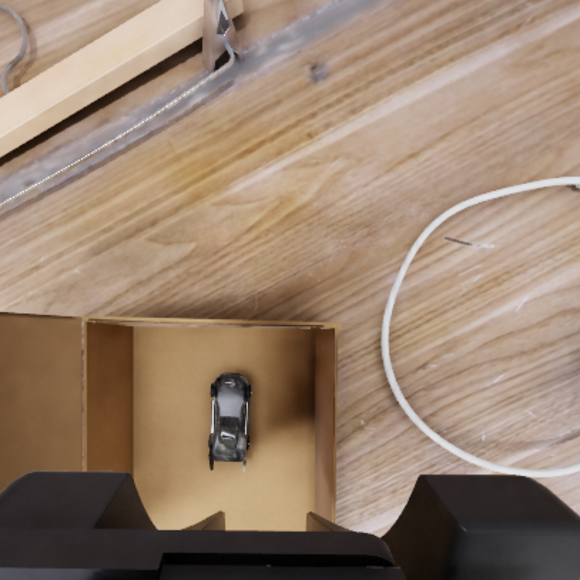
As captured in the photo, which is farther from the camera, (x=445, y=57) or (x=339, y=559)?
(x=445, y=57)

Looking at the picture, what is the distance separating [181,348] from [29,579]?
0.19 meters

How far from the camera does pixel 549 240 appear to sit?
0.861 feet

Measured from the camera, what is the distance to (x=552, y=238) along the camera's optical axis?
0.863 ft

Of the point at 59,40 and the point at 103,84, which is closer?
the point at 103,84

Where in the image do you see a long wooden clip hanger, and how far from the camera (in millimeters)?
(150, 30), 232 millimeters

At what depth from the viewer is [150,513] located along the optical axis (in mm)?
178

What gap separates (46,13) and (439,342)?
392 mm

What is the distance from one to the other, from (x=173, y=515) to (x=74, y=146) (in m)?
0.29

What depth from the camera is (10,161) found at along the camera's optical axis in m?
0.22

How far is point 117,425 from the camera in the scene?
169 millimetres

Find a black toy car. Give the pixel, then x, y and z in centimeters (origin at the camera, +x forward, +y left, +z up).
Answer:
(231, 446), at (18.3, 4.4, -11.3)

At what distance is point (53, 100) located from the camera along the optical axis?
0.707 feet

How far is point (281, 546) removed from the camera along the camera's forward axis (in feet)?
0.10

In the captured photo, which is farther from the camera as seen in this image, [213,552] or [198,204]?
[198,204]

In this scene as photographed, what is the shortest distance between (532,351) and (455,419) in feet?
0.26

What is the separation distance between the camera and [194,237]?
23.0 centimetres

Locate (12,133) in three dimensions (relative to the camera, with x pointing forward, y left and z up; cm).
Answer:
(21.0, 20.0, 10.5)

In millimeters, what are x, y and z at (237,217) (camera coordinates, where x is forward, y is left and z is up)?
(237, 46, 49)
